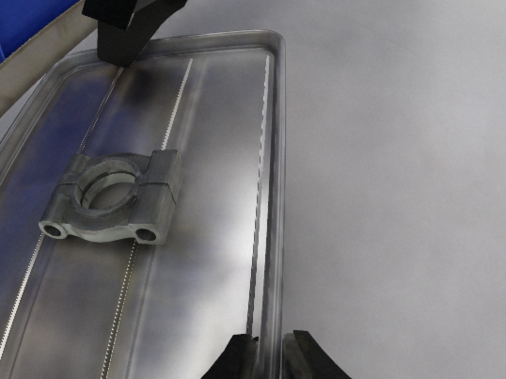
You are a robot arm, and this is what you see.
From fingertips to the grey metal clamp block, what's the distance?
0.101 meters.
